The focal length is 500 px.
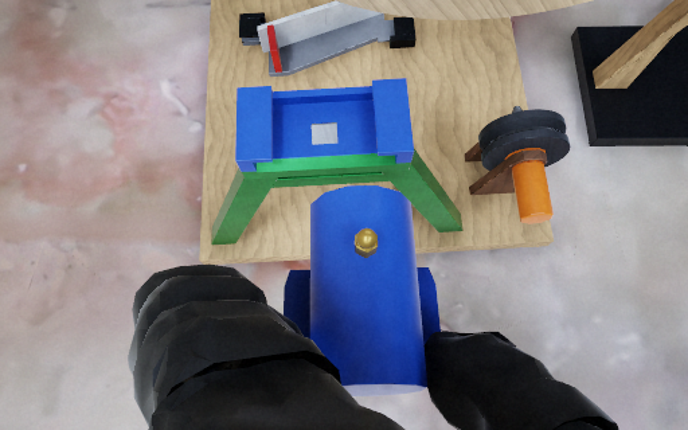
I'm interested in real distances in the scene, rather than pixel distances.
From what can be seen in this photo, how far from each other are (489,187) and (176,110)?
7.42 inches

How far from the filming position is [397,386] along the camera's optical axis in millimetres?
106

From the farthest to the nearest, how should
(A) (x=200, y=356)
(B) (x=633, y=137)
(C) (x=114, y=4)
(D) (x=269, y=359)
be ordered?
(C) (x=114, y=4) > (B) (x=633, y=137) > (D) (x=269, y=359) > (A) (x=200, y=356)

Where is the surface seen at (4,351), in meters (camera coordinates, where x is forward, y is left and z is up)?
(0.260, 0.175, -0.070)

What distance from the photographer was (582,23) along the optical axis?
320mm

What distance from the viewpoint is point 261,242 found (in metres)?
0.264

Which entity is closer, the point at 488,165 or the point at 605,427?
the point at 605,427

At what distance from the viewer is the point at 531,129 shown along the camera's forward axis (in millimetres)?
223

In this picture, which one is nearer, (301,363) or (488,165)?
(301,363)

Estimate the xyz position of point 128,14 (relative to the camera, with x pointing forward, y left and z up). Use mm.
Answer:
(330, 141, 131)

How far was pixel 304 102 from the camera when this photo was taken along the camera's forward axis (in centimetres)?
16.0

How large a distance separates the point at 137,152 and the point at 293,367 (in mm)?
264

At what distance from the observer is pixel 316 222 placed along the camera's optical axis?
0.125 meters

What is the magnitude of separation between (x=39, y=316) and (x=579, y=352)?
0.280 m

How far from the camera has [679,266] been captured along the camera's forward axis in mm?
267

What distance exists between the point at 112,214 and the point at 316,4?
0.575 ft

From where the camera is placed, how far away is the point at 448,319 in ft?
0.856

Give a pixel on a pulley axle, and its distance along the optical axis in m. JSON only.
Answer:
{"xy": [540, 203], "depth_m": 0.224}
